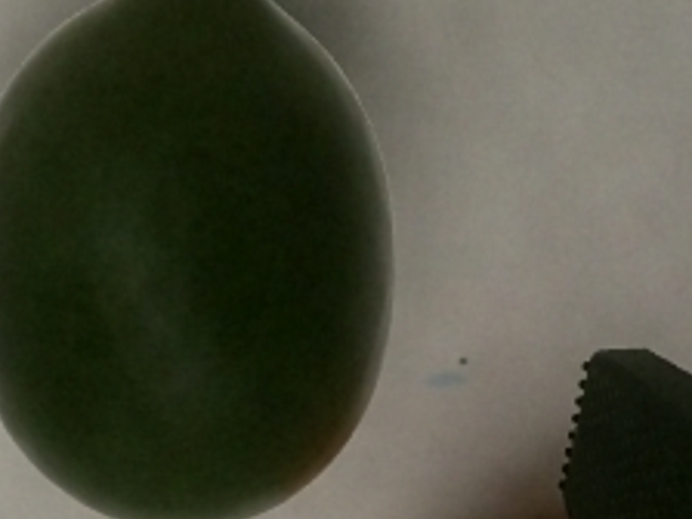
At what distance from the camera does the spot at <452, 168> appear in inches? 7.4 inches.
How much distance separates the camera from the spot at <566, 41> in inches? 7.1 inches.
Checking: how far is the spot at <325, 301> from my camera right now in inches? 5.1 inches.
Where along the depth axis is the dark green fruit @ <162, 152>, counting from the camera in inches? 4.7 inches.
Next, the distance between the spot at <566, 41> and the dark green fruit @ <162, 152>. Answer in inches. 3.3 inches.
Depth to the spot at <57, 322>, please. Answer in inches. 4.9 inches.
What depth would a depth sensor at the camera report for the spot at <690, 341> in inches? 8.3 inches.
